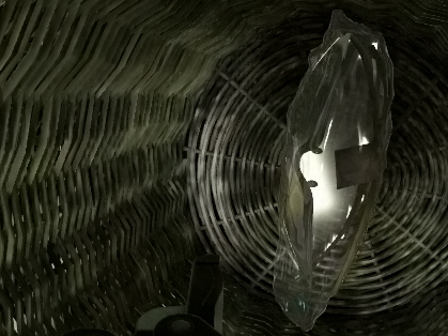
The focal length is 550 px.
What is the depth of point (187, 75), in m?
0.261
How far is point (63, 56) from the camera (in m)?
0.157
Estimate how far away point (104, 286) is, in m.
0.218
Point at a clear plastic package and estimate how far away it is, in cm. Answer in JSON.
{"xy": [344, 79], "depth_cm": 24.7}
